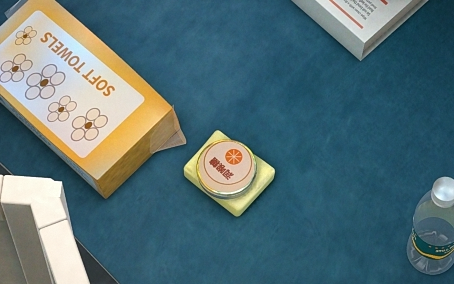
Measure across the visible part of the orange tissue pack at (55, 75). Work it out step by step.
Physical size ≈ 26.1 cm
Edges: (1, 25), (147, 159)
Size in the image = √((147 − 1)² + (159 − 25)²) = 198 px
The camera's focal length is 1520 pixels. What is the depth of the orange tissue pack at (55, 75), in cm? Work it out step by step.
Distance = focal length × physical size ÷ size in the image = 1520 × 26.1 ÷ 198 = 200.4 cm
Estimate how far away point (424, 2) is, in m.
2.091
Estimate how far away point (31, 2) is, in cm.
201.0
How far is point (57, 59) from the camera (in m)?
1.976
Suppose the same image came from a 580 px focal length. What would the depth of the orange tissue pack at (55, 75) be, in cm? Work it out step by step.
Distance = focal length × physical size ÷ size in the image = 580 × 26.1 ÷ 198 = 76.5 cm
